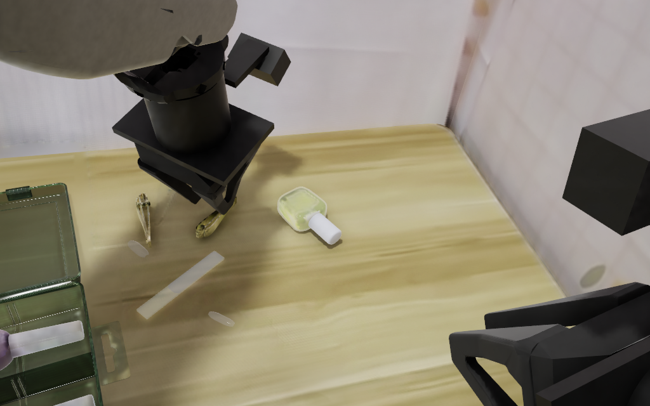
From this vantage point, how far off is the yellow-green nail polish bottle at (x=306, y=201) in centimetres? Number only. 55.0
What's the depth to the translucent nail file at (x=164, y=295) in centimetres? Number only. 48.1
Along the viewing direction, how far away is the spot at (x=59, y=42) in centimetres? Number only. 23.5
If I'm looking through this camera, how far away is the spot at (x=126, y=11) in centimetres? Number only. 26.0
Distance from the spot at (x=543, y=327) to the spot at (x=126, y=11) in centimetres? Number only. 21.3
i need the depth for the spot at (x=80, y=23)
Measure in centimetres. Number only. 23.9
